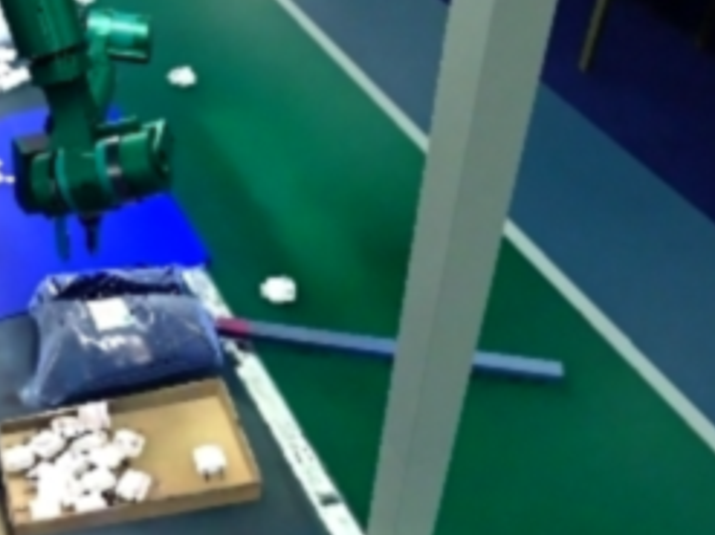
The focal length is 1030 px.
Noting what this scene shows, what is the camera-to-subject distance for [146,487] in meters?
1.215

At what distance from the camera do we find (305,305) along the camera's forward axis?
151.6 cm

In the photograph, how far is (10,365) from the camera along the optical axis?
1.356 m

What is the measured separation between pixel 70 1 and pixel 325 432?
65.6 centimetres

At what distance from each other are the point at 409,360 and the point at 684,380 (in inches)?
30.18

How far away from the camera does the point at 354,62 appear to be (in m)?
2.100

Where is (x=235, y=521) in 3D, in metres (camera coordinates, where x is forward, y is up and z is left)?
(1.207, -0.303, 0.146)

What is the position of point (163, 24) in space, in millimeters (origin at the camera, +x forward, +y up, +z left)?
(2142, 507, 410)

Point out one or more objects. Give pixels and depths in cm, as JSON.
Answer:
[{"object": "long thin bar", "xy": [227, 331], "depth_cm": 142.7}, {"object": "brown cardboard tray", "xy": [169, 414], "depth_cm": 131.9}]

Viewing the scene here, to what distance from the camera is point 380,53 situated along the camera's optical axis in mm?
2139

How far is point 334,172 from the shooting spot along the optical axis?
1.789m

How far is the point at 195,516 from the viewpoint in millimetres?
1206

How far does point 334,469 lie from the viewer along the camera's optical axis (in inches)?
50.55
